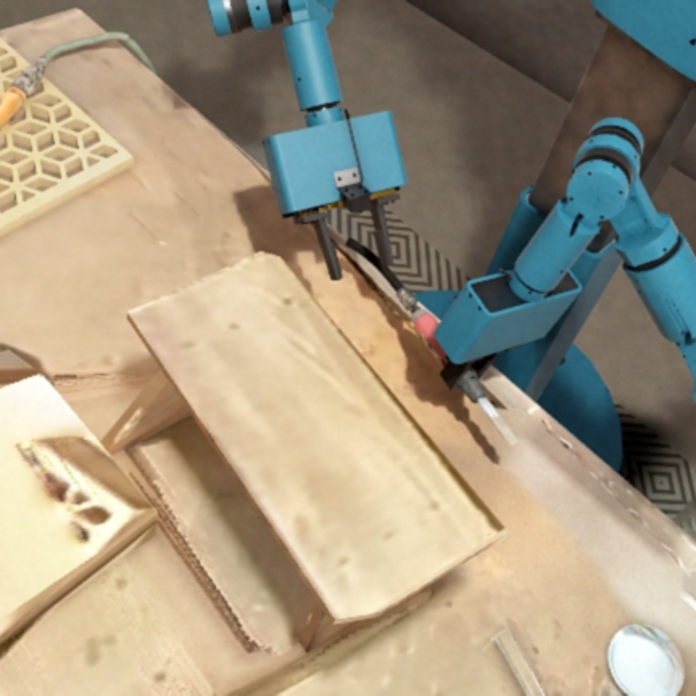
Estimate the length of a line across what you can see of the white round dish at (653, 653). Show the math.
Real span ≈ 8.5 cm
Opposite edges: (609, 660), (683, 660)
Span in the image = 683 - 609 = 74 px
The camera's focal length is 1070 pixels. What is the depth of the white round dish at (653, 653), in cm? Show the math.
Distance = focal length × real span / span in the image = 1070 × 8.5 / 74 = 122.9 cm
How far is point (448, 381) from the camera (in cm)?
120.0
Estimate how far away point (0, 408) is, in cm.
110.2
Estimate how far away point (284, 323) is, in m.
1.084
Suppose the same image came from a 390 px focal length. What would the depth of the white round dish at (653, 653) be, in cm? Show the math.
Distance = focal length × real span / span in the image = 390 × 8.5 / 74 = 44.8 cm
